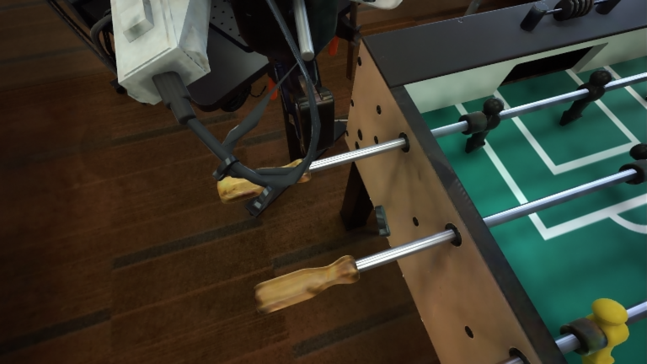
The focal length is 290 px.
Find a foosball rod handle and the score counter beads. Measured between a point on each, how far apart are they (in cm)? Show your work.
Foosball rod handle: pixel (299, 282), depth ≈ 32.3 cm
Score counter beads: pixel (564, 4), depth ≈ 47.8 cm
Offset in the image plane ≈ 59.6 cm
Depth offset = 47.8 − 32.3 = 15.5 cm
Total distance = √(offset in the image plane² + depth offset²) = √(59.6² + 15.5²) = 61.6 cm
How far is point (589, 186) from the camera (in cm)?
39.7
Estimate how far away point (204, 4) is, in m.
0.16
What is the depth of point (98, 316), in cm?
103.5
